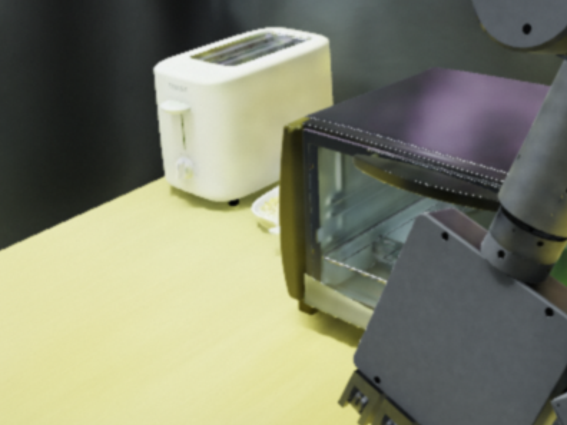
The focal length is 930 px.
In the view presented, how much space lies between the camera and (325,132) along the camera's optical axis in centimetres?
79.1

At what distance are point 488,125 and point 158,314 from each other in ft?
1.241

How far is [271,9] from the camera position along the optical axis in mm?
1437

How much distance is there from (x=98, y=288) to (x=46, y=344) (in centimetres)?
10.7

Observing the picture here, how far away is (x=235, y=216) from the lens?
1.123 m

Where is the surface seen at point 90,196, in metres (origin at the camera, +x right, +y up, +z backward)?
(-0.282, 0.023, -1.365)

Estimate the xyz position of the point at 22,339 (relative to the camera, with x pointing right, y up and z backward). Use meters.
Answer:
(-0.254, -0.124, -0.906)

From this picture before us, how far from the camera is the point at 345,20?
135.6cm

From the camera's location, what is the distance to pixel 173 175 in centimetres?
116.5

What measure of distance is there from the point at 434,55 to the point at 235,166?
1.331 ft

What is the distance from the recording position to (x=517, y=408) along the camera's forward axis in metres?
0.524

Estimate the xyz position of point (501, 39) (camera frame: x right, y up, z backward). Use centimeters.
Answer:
(9.4, 7.5, -39.8)

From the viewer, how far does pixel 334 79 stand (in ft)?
4.642

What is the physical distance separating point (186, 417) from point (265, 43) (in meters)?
0.571

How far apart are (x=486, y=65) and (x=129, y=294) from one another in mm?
637

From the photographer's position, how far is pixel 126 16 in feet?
4.477

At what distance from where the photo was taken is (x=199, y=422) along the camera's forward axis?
0.776 metres
